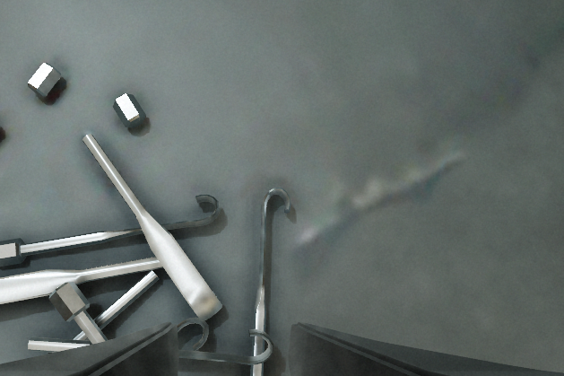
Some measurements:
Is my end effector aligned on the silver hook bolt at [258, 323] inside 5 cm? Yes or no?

No

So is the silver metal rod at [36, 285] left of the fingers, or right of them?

left

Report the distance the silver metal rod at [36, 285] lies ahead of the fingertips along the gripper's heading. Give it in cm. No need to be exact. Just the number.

7

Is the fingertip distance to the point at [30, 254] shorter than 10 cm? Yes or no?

No

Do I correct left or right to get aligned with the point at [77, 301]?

left

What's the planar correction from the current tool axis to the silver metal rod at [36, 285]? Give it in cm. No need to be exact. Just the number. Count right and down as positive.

(-8, 5)

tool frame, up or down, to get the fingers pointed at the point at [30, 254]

down

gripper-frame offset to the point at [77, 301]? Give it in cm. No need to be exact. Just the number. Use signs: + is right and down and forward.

(-6, 4, 6)

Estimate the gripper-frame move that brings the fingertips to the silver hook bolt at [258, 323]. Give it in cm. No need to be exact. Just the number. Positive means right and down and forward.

(1, 6, 6)

